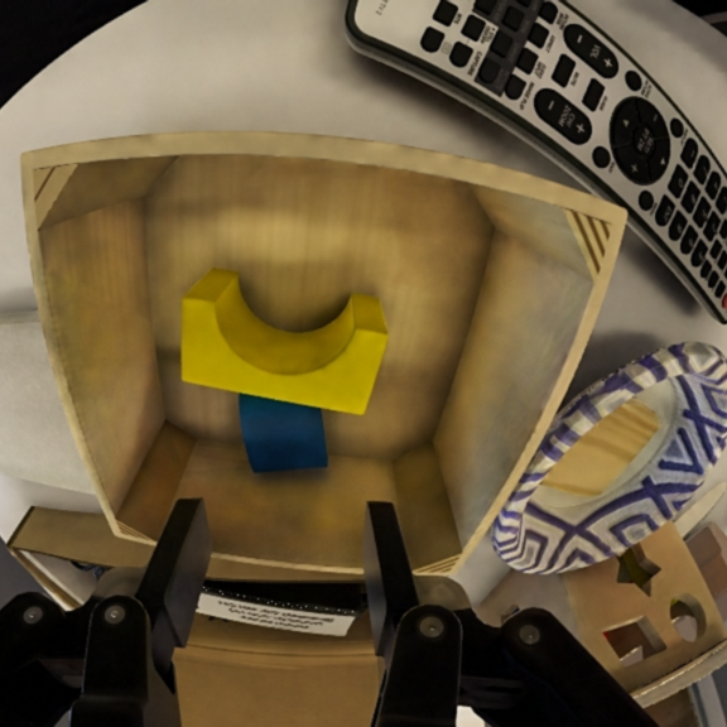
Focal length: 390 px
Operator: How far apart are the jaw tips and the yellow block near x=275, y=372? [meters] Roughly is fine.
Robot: 0.04
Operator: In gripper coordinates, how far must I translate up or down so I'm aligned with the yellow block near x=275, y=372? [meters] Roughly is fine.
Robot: up: 0.04
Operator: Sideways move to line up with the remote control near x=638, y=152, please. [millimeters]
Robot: right: 112
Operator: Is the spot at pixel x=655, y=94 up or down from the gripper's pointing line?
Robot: up
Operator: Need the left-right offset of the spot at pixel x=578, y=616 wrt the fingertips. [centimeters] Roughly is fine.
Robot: right: 16
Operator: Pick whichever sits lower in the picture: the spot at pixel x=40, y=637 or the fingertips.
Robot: the spot at pixel x=40, y=637
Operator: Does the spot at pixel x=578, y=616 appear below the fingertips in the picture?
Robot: yes
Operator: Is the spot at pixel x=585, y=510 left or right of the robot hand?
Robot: right
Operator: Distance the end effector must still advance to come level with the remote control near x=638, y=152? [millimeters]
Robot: 12
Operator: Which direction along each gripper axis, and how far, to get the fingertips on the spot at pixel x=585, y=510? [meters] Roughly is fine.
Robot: right: 0.17, then down: 0.07, then forward: 0.06
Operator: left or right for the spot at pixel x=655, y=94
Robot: right
